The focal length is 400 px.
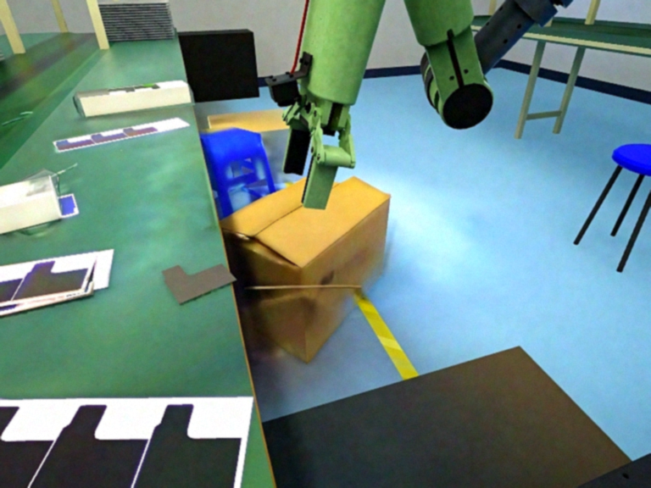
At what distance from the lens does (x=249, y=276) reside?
1.358 m

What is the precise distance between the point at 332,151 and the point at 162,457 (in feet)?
0.877

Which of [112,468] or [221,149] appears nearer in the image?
[112,468]

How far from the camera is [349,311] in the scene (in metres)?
1.584

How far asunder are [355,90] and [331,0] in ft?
0.231

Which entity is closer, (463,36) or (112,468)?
(112,468)

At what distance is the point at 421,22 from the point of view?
16.49 inches

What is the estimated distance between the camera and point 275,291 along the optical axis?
1309 millimetres

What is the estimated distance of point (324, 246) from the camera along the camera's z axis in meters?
1.304

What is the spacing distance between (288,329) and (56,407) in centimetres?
106.0

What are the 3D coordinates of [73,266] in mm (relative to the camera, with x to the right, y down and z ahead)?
(-292, 26, 466)

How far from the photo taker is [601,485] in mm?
683

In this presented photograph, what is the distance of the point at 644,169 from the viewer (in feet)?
5.217

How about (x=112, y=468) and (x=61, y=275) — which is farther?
(x=61, y=275)

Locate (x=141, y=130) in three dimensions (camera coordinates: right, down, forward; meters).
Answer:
(-0.419, -0.257, 0.913)

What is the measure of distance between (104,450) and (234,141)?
1.868m

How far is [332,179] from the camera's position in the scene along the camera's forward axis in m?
0.375
